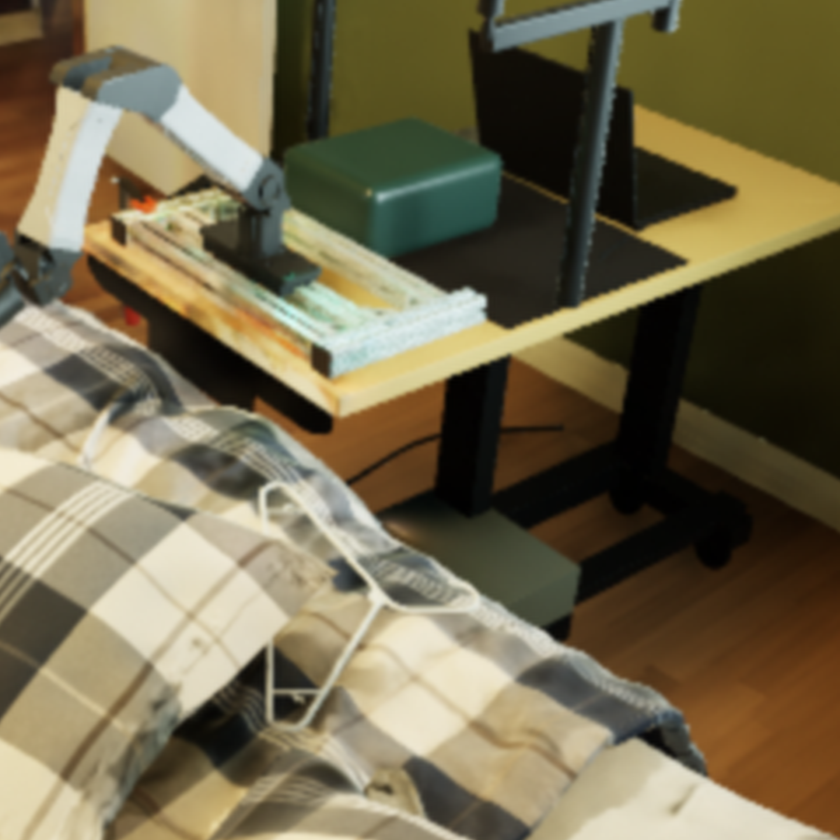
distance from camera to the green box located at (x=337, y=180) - 7.2 feet
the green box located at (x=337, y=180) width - 1.0 feet
